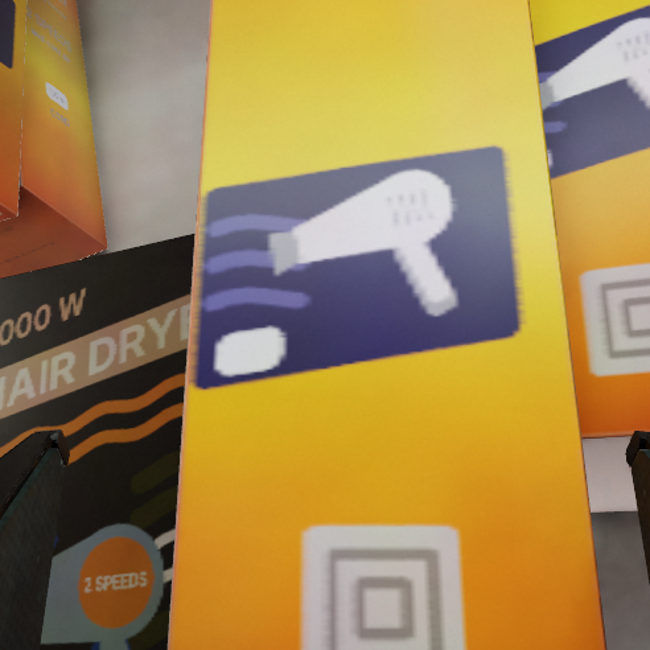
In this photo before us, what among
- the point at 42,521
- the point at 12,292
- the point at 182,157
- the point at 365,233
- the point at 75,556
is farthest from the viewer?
the point at 182,157

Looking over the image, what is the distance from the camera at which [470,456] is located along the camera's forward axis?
0.354 feet

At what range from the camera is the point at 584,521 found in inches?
4.14

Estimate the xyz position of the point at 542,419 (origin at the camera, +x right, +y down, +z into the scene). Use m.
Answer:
(0.030, 0.013, 0.110)

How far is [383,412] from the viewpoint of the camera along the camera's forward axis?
0.360ft

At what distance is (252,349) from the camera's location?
0.113 m

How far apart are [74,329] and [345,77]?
15.7 cm

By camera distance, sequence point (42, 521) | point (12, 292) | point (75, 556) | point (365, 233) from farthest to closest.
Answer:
point (12, 292) > point (75, 556) > point (365, 233) > point (42, 521)

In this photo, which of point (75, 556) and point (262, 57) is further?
point (75, 556)

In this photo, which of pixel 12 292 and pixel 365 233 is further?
pixel 12 292

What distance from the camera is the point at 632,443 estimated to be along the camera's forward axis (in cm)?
10.6

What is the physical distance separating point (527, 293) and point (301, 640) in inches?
2.25

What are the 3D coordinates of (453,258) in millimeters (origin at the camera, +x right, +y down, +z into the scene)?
(19, -10, 119)

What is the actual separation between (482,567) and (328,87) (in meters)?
0.077

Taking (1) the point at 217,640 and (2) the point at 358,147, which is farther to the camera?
(2) the point at 358,147

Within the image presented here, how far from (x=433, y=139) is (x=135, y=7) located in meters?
0.296

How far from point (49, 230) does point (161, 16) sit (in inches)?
4.86

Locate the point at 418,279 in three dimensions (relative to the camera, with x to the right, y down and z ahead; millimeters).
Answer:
(14, -7, 117)

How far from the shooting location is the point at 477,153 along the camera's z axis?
125 millimetres

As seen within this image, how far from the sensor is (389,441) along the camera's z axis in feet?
0.355

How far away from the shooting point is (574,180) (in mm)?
156

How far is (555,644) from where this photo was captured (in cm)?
10.0

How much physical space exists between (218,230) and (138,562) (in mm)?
135
